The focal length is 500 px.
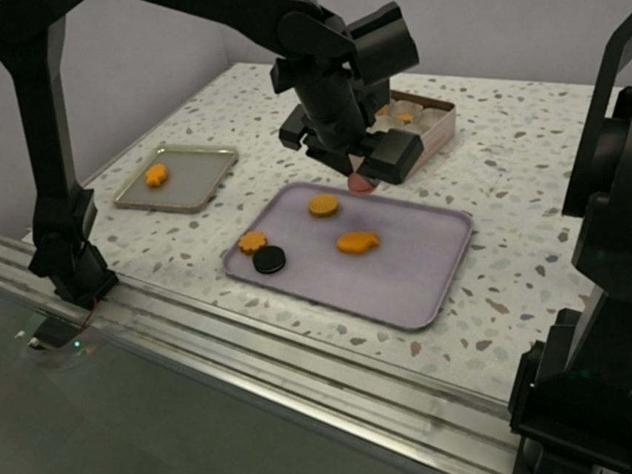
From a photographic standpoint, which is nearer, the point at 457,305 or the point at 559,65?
the point at 457,305

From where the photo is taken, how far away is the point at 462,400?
51.4 centimetres

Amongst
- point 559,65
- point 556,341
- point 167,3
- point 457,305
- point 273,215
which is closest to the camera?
point 556,341

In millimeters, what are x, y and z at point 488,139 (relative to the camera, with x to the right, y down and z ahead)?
(287, -162, 848)

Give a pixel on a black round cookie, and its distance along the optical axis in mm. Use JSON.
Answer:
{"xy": [265, 259], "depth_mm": 683}

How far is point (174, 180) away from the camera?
890mm

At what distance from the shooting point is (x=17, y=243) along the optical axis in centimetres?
82.0

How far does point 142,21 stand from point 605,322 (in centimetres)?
105.2

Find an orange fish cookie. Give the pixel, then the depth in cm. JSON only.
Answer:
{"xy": [354, 244], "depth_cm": 68.0}

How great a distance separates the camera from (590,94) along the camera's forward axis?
2.969 feet

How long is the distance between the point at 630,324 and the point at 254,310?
1.529 feet

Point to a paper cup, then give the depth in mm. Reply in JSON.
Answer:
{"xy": [410, 107], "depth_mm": 903}

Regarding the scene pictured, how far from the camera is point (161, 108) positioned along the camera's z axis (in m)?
1.127

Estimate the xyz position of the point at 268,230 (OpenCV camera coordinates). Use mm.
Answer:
(-71, -10, 749)

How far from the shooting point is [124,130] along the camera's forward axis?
1051mm

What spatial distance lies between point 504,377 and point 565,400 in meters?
0.163

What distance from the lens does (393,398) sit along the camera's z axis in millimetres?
518

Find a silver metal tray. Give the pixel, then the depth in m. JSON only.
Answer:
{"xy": [189, 168], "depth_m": 0.914}

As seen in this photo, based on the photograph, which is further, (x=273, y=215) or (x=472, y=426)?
(x=273, y=215)

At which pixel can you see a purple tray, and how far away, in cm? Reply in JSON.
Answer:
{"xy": [429, 238], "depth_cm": 68.8}

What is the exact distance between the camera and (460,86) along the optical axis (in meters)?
0.996

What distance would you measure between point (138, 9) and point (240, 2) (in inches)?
26.44
